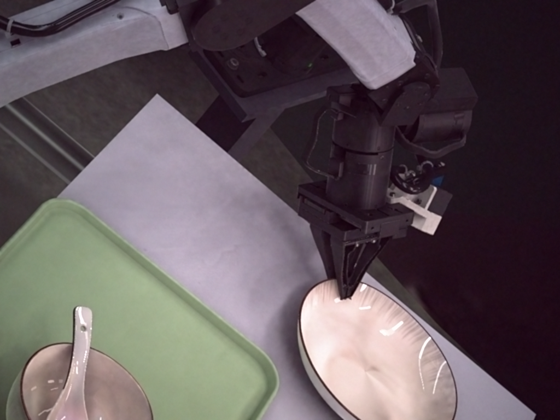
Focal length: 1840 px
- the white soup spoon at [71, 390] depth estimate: 1.46 meters
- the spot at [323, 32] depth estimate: 1.52 meters
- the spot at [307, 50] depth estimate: 1.92 meters
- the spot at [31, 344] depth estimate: 1.53 meters
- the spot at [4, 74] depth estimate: 1.42 meters
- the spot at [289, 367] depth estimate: 1.69 meters
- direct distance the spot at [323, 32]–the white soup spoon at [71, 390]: 0.36 meters
